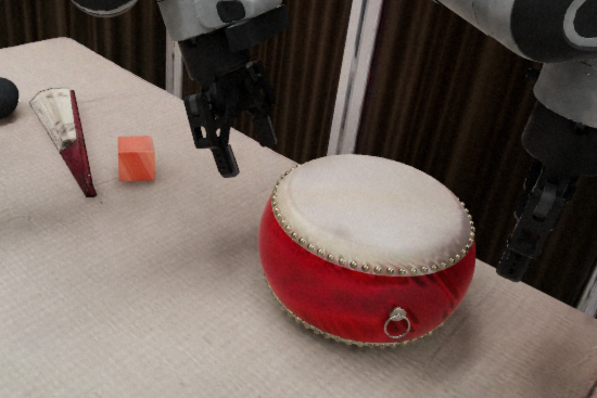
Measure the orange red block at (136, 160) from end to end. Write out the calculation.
Actual size ≈ 6.8 cm
Opposite edges: (136, 135), (136, 180)
Size in pixels = 180 - 135 = 45 px
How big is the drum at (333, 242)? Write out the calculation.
Actual size ≈ 22.3 cm
Opposite edges: (259, 224), (471, 277)
Size in pixels = sqrt((471 - 259)^2 + (277 - 224)^2) = 219 px
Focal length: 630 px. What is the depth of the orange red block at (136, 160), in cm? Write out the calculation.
Depth = focal length * actual size / size in pixels = 630 * 6.8 / 45 = 95.2 cm
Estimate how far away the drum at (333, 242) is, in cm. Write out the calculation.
Depth = focal length * actual size / size in pixels = 630 * 22.3 / 219 = 64.2 cm
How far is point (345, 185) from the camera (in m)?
0.703
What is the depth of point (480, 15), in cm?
46.8
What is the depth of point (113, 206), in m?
0.871
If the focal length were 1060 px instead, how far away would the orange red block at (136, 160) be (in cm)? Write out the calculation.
Depth = focal length * actual size / size in pixels = 1060 * 6.8 / 45 = 160.2 cm
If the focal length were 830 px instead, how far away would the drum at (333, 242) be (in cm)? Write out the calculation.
Depth = focal length * actual size / size in pixels = 830 * 22.3 / 219 = 84.5 cm
